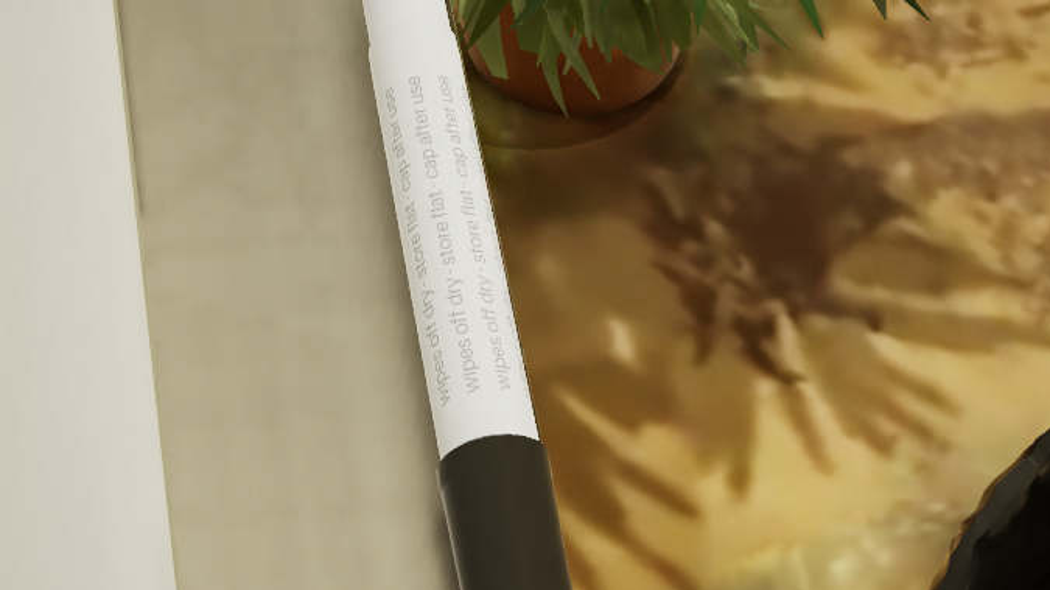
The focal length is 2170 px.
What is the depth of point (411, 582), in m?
0.34
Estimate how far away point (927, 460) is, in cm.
128.8
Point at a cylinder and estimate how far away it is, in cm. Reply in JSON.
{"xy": [495, 530], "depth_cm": 32.5}
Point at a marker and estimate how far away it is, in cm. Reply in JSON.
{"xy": [437, 266], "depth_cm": 34.9}
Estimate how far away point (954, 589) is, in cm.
96.6
